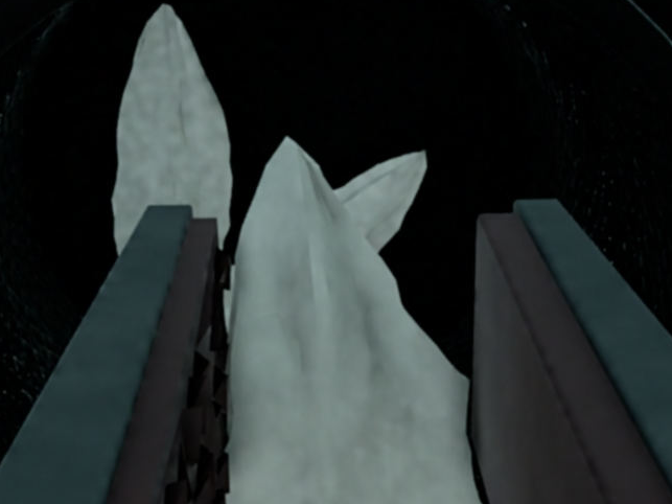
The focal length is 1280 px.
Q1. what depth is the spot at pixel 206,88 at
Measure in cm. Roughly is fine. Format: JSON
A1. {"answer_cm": 20}

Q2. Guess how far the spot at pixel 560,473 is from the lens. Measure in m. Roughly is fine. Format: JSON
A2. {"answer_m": 0.07}

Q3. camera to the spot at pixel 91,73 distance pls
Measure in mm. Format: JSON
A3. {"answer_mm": 202}

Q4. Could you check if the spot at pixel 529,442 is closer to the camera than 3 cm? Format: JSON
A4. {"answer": false}

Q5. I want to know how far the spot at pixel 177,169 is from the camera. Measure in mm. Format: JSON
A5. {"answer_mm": 201}

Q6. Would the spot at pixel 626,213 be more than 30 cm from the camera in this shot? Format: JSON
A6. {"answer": false}

